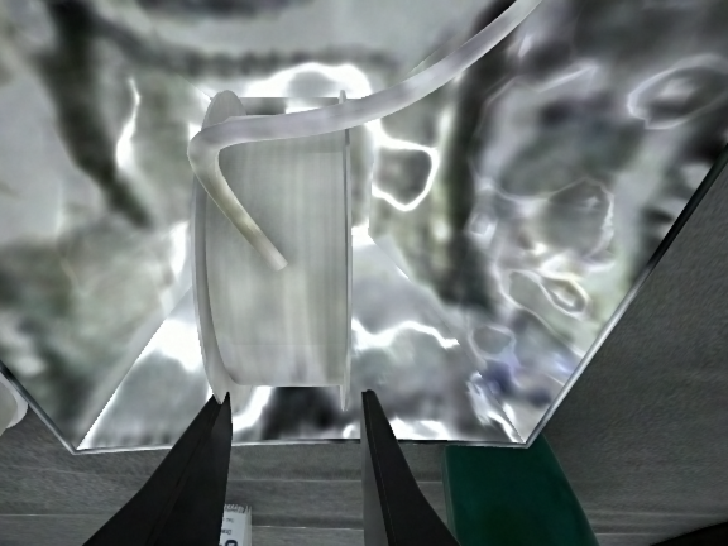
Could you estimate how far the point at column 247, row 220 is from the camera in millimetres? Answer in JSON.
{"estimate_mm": 66}

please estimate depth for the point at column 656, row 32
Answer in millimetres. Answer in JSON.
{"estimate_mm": 86}

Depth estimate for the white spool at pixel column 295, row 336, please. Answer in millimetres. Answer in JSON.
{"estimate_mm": 78}

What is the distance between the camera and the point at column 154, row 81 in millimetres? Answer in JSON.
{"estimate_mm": 108}

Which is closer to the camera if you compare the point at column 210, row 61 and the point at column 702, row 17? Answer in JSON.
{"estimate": "point at column 702, row 17"}

